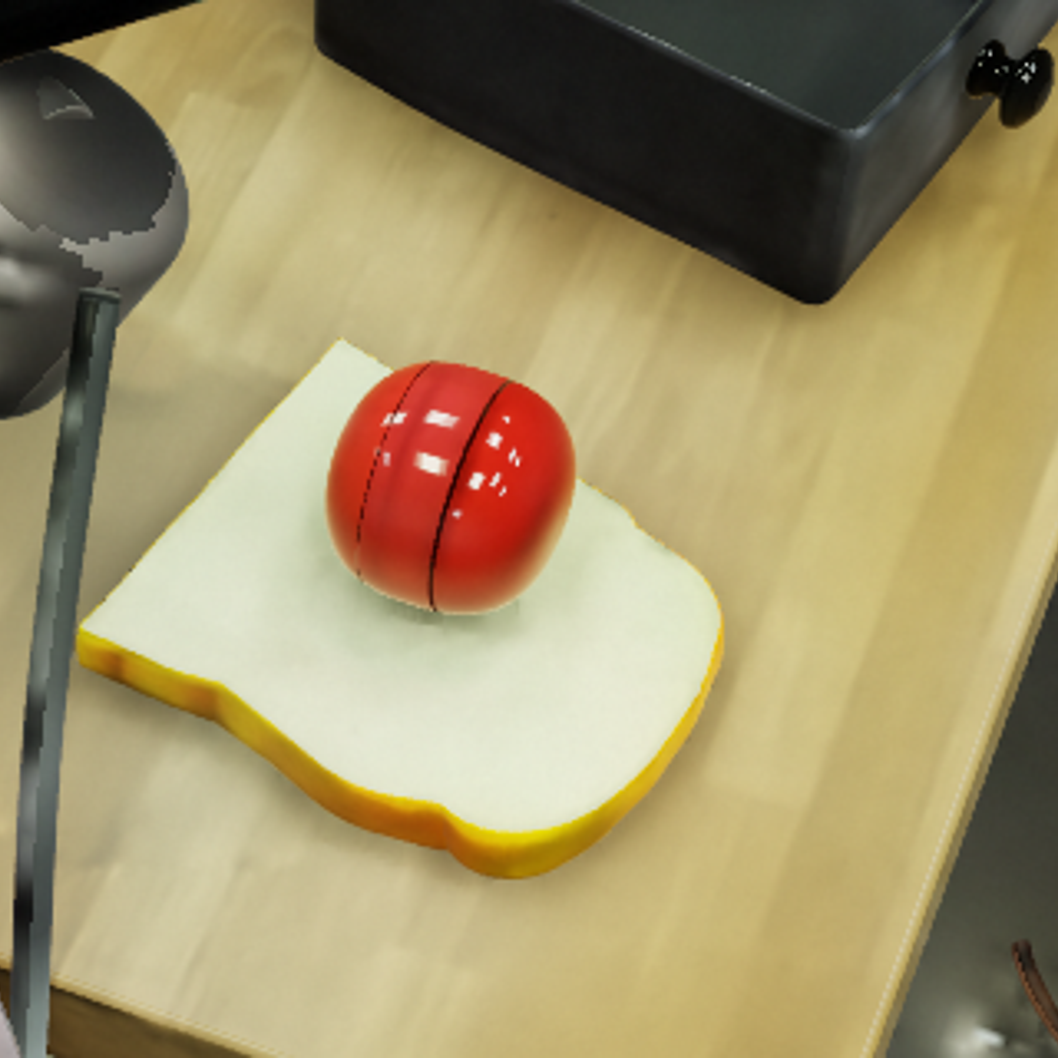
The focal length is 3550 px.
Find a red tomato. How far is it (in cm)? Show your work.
Pixel: (434, 444)
Edges: (385, 594), (465, 363)
Span in the image = √((465 − 385)² + (594 − 363)²) = 244 px
Actual span ≈ 5.7 cm
Depth = focal length × actual span ÷ span in the image = 3550 × 5.7 ÷ 244 = 82.9 cm
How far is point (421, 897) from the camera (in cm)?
81.9
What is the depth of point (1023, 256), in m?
0.941
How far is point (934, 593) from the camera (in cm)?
87.6
